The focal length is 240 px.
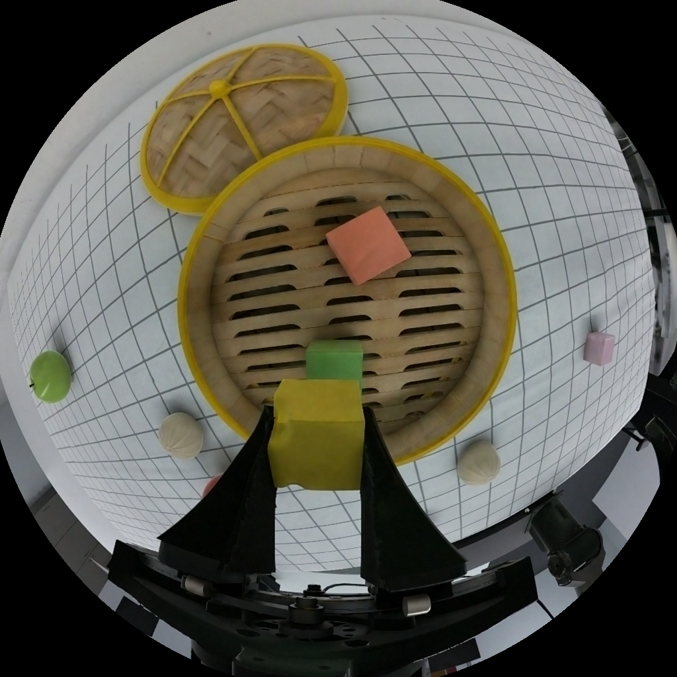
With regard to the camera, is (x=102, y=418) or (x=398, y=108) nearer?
(x=398, y=108)

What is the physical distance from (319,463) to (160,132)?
0.302 metres

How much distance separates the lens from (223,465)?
0.755 feet

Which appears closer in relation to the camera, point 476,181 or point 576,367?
point 476,181

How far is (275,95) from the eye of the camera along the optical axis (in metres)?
0.124

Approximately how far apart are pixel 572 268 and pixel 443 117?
21.6cm

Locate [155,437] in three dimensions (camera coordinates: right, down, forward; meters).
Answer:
(-0.229, 0.124, 0.227)

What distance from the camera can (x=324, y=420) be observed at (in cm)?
7.6

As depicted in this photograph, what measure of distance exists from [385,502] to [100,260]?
34.8 centimetres

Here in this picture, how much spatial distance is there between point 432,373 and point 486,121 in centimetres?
26.8

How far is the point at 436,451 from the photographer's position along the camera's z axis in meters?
0.225

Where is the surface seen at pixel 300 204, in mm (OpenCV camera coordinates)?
(-26, -92, 149)

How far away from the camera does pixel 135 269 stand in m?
0.183

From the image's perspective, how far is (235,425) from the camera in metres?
0.144

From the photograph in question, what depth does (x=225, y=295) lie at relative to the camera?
0.164 metres

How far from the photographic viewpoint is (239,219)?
15.2 centimetres

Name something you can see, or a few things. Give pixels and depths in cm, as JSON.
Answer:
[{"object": "bun", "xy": [186, 435], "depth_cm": 19.4}, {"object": "yellow cube", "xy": [320, 414], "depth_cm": 8.0}, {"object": "steamer basket", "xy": [207, 285], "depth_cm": 15.7}, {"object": "orange cube", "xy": [365, 248], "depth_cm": 12.5}, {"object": "green apple", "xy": [67, 381], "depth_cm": 19.2}, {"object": "pink cube", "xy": [597, 356], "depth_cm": 17.7}]
